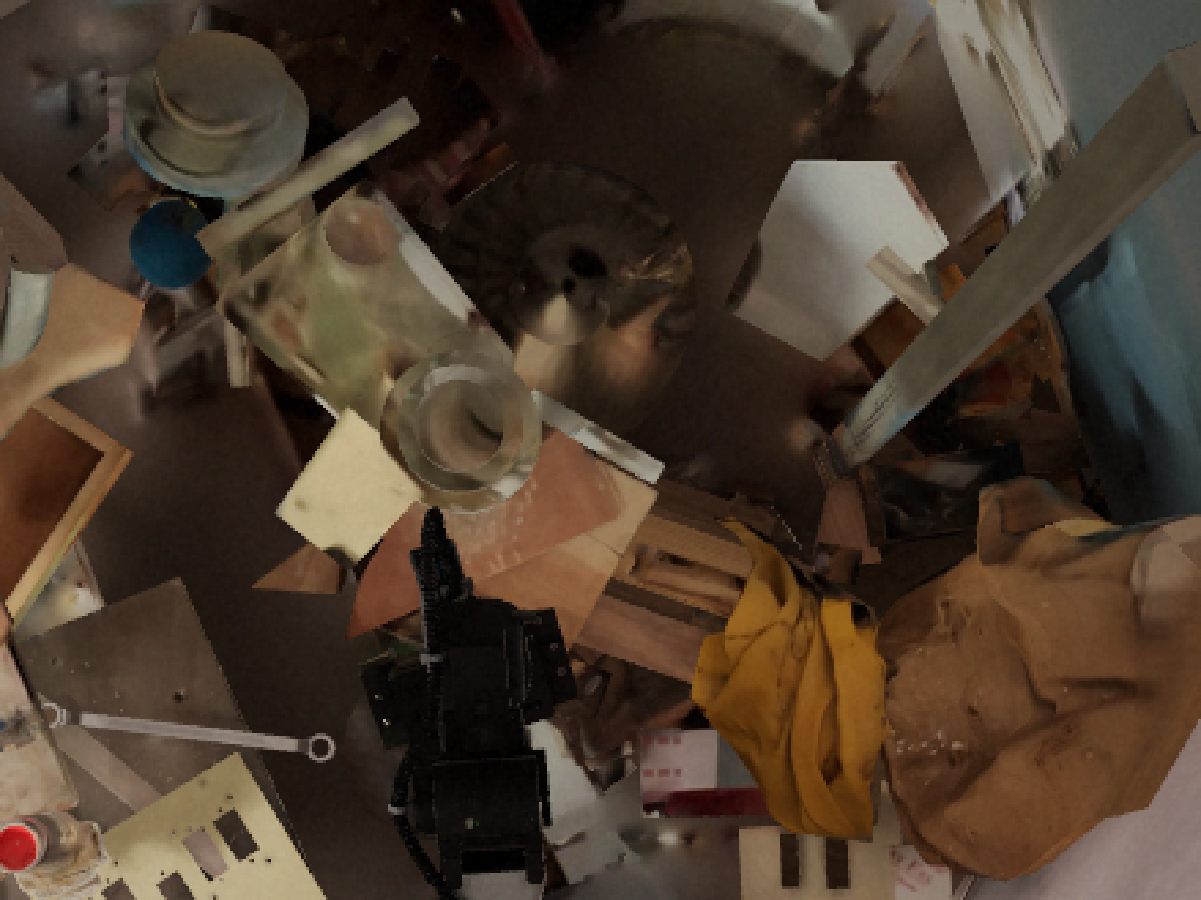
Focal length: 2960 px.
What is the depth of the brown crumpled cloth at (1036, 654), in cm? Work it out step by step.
Actual size ≈ 33.8 cm
Endpoints: (1036, 479), (1036, 869)
Apparent size = 869 - 479 = 390 px
Depth = focal length × actual size / apparent size = 2960 × 33.8 / 390 = 256.5 cm
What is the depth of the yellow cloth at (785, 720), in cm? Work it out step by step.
Actual size ≈ 23.7 cm
Endpoints: (776, 820), (801, 570)
Apparent size = √((801 - 776)² + (820 - 570)²) = 251 px
Depth = focal length × actual size / apparent size = 2960 × 23.7 / 251 = 279.5 cm
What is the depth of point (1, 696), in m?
2.190
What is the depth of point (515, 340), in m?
2.720
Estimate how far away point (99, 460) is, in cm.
251.9
